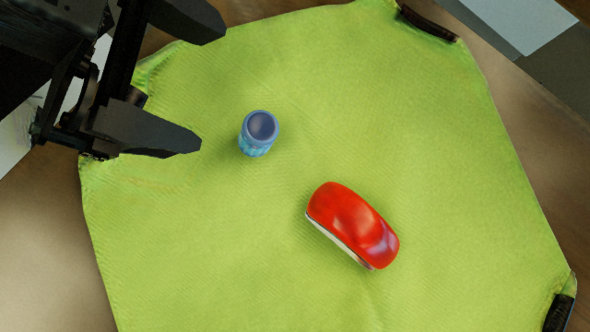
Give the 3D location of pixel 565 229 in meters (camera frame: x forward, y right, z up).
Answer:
(0.346, 0.192, -0.045)

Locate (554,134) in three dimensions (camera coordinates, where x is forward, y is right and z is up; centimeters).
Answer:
(36.2, 19.3, 2.4)

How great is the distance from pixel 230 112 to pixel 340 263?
0.120 meters

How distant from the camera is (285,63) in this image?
333 millimetres

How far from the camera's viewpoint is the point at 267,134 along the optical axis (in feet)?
0.920

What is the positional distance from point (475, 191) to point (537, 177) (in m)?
0.053

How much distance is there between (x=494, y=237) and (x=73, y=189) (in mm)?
274

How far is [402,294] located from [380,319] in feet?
0.071

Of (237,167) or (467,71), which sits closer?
(237,167)

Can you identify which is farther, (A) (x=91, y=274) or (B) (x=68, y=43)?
(A) (x=91, y=274)

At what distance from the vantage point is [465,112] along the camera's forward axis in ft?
1.149

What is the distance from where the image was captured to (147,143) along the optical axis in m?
0.207

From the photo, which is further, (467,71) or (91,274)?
(467,71)

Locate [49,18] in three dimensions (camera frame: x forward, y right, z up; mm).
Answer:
(168, -84, 50)

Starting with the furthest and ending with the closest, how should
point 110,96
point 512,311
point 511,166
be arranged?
1. point 511,166
2. point 512,311
3. point 110,96

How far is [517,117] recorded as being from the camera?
14.16 inches

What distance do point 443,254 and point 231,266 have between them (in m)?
0.139

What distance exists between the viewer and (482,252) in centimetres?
32.9

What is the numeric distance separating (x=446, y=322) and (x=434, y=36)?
0.199 m

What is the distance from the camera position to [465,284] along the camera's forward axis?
32.1cm

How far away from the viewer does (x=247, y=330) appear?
0.952 ft

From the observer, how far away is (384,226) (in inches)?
11.44

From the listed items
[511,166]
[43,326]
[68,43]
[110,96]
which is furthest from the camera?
[511,166]
